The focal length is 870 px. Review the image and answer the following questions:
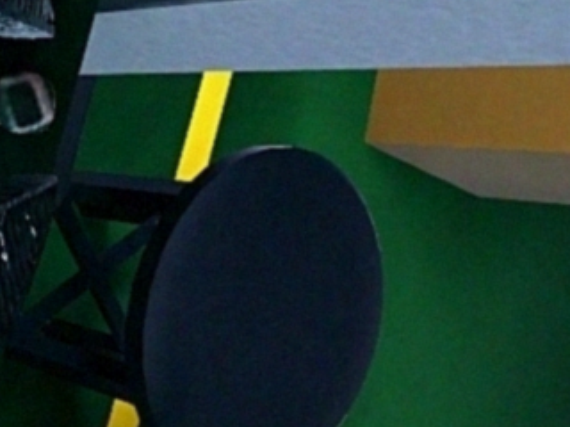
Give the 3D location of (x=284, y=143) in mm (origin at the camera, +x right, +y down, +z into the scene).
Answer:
(0, -115, 1411)

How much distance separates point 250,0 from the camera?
29.0 cm

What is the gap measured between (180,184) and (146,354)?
16.7 centimetres

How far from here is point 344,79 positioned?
1.507 metres

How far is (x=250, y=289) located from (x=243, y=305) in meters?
0.014

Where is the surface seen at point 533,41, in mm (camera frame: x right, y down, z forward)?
(78, -54, 263)

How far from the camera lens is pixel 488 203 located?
191.1 centimetres

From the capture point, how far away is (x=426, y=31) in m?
0.276

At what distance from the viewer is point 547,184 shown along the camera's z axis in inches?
61.80

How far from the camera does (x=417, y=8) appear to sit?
257 mm

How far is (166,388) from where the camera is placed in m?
0.677

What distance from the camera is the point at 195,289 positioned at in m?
0.683

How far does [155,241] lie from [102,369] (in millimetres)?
156

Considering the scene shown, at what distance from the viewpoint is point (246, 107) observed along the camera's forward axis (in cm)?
134.3

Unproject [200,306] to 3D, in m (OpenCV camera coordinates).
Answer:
(-0.065, 0.072, 0.687)
